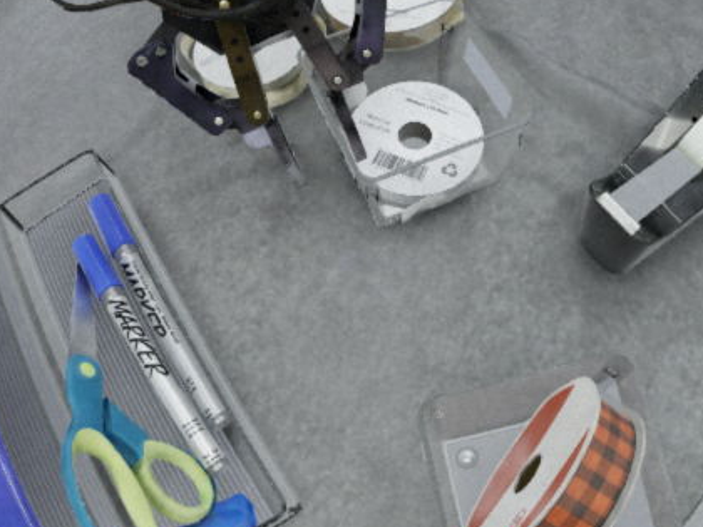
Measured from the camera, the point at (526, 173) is 14.8 in away.
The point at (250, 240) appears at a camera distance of 14.9 in.
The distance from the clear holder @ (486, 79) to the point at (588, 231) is 4.0 in.
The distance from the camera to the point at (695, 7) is 16.5 in.
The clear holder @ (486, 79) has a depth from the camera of 13.4 in.
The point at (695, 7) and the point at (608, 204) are 10.3 in apart.
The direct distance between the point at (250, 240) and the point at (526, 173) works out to 6.8 in.
